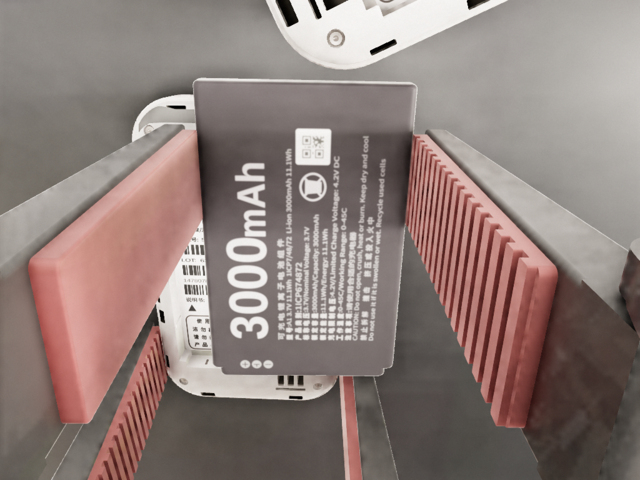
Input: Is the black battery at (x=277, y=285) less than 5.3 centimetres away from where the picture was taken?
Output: No.
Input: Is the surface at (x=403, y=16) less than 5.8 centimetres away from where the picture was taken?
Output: No.
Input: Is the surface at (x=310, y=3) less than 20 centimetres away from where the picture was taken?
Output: Yes.
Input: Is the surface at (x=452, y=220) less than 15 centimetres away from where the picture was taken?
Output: Yes.
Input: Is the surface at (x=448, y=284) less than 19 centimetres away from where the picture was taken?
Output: Yes.
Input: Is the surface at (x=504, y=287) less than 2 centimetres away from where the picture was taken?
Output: No.
